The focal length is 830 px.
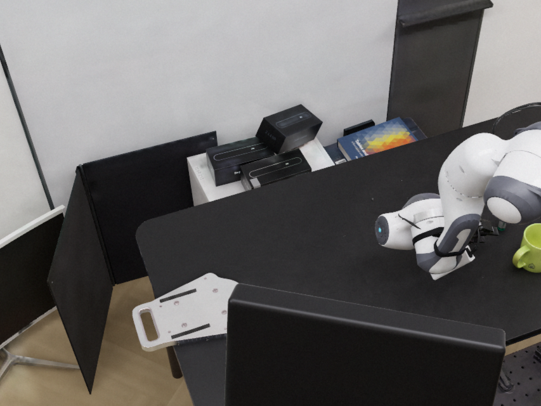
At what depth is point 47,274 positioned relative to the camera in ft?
9.092

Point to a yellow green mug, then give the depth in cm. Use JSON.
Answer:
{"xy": [536, 250], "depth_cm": 205.2}

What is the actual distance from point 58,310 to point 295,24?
3.605ft

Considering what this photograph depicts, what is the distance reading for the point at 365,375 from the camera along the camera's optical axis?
914mm

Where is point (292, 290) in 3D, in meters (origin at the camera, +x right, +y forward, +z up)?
(0.056, 2.103, -0.220)

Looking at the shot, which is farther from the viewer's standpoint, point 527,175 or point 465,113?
point 465,113

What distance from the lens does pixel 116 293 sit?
9.983 ft

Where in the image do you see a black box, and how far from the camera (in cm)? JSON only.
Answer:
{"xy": [283, 125], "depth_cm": 261.6}

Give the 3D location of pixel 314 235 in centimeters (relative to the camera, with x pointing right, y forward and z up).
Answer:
(11.7, 222.3, -8.5)

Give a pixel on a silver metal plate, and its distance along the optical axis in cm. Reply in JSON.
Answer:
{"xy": [203, 294], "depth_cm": 207.8}

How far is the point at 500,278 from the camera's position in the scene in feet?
6.911

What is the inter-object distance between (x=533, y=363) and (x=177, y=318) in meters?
0.831

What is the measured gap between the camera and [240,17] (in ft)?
8.008

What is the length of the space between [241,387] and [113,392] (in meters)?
1.918

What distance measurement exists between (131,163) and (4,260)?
1.616ft

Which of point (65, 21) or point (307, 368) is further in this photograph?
point (65, 21)

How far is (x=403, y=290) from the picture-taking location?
82.37 inches

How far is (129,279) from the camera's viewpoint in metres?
3.070

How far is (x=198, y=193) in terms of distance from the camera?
2.724 meters

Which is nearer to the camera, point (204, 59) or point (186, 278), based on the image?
point (186, 278)
